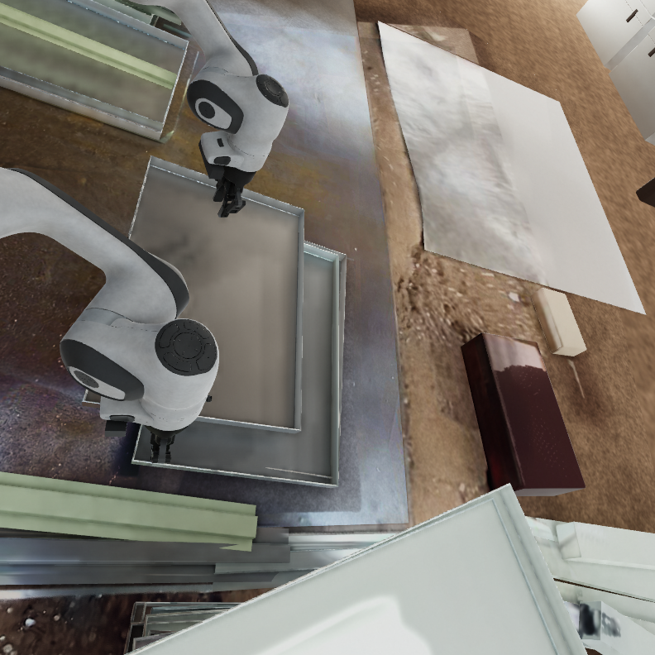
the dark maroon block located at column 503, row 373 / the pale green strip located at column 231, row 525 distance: 31.0 inches
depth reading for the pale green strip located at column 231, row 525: 36.7 inches
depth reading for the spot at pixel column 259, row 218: 49.2 inches
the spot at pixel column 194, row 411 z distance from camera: 25.6 inches
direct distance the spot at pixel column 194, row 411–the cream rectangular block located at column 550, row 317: 52.5 inches
